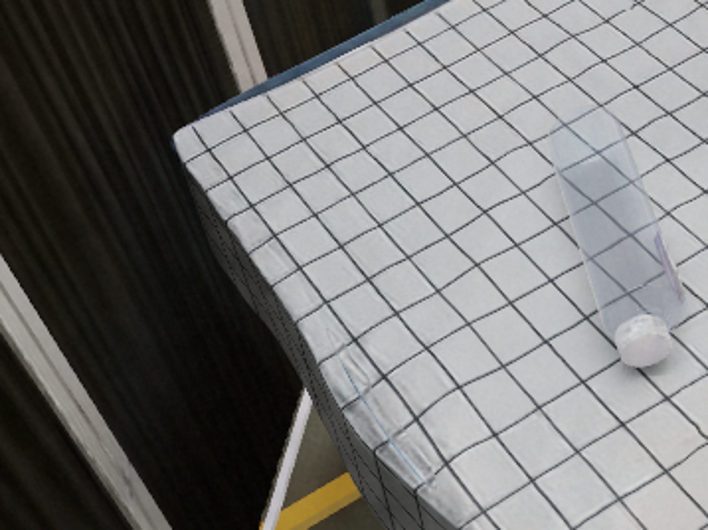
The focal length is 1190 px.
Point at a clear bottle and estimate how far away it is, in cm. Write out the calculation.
Location: (633, 240)
Edge pixels: (575, 237), (653, 211)
Span in pixels = √((653 − 575)² + (237 − 211)²) = 82 px
Real span ≈ 6.0 cm
Distance from the camera = focal length × real span ÷ span in pixels = 1190 × 6.0 ÷ 82 = 87.1 cm
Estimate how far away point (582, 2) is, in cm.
115.5
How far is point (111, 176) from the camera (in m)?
1.142
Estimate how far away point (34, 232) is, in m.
1.016
